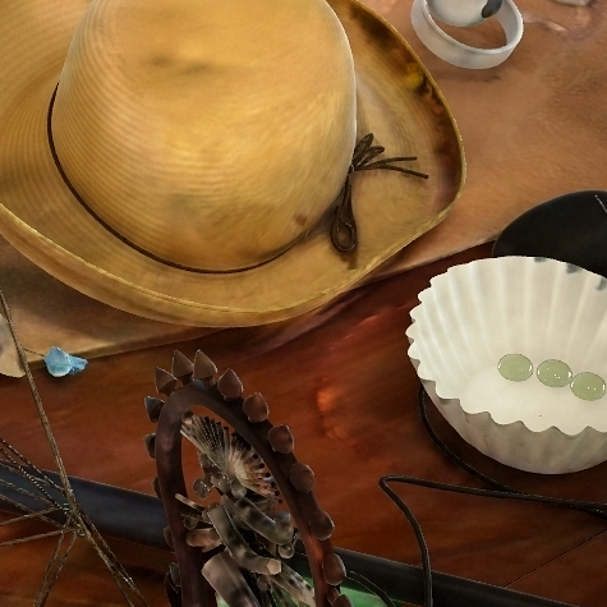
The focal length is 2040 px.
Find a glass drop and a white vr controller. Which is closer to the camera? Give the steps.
Glass drop: pixel (551, 372), depth ≈ 110.4 cm
White vr controller: pixel (464, 9), depth ≈ 131.1 cm
Compare the depths: 110.4 < 131.1
Closer: glass drop
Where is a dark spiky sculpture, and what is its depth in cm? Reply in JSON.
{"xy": [237, 566], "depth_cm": 83.5}
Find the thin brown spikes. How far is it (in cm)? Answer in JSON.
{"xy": [77, 510], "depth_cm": 88.0}
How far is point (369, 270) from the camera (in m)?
1.130
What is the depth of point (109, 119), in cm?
111.0
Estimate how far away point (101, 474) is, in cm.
105.4
